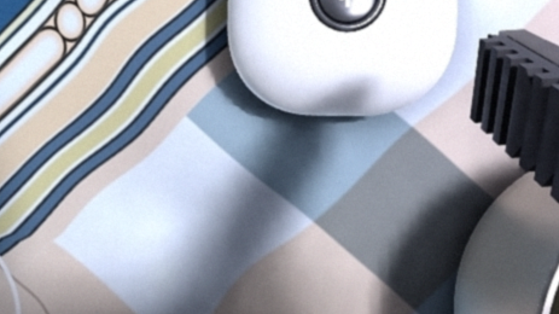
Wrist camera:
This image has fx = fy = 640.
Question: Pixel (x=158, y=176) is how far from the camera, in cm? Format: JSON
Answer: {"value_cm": 14.6}

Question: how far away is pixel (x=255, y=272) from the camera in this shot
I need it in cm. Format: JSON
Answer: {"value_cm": 14.7}

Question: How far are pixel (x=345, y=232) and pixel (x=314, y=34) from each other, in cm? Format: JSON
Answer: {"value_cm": 4.7}

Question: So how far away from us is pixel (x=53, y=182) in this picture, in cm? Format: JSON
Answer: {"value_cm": 14.5}

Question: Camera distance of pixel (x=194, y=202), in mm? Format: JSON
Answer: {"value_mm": 147}

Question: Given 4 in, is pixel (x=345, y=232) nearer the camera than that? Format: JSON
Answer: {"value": false}

